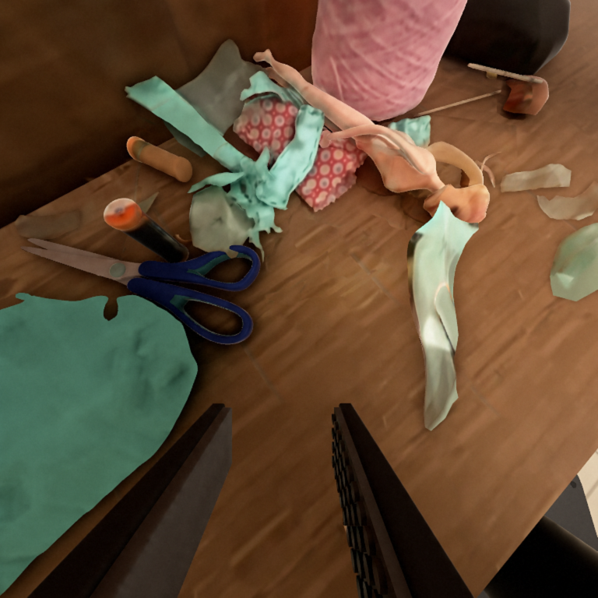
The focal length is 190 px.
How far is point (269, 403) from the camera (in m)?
0.15
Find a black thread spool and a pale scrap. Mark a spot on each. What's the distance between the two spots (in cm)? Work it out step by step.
Black thread spool: pixel (163, 241), depth ≈ 14.5 cm
Pale scrap: pixel (216, 218), depth ≈ 16.3 cm
Offset across the image ≈ 4.2 cm
Depth offset = 16.3 - 14.5 = 1.8 cm
Total distance = √(offset across the image² + depth offset²) = √(4.2² + 1.8²) = 4.6 cm
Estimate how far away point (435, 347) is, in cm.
13.5
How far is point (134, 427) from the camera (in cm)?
12.9
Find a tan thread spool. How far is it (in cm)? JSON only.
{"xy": [160, 158], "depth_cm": 18.0}
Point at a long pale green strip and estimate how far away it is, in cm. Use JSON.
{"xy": [444, 237], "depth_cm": 13.2}
